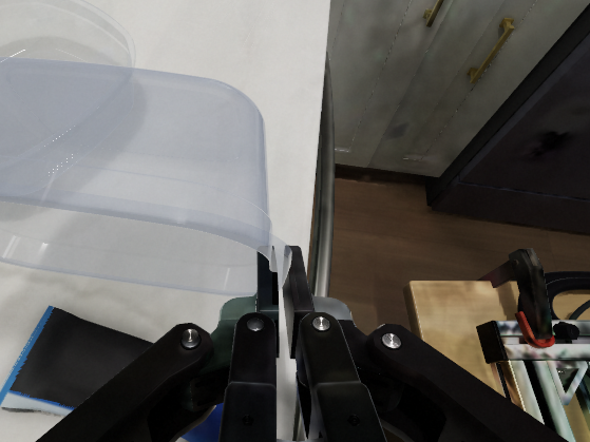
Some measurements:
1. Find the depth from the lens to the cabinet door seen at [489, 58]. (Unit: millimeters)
Roughly 811 millimeters
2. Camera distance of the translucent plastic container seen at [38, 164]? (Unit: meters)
Roughly 0.097 meters
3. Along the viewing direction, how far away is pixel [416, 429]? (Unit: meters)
Roughly 0.111 meters
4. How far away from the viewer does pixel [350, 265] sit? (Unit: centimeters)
Roughly 123.8 centimeters
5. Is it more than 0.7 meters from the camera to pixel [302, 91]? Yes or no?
No
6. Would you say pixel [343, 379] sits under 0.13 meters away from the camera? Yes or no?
Yes
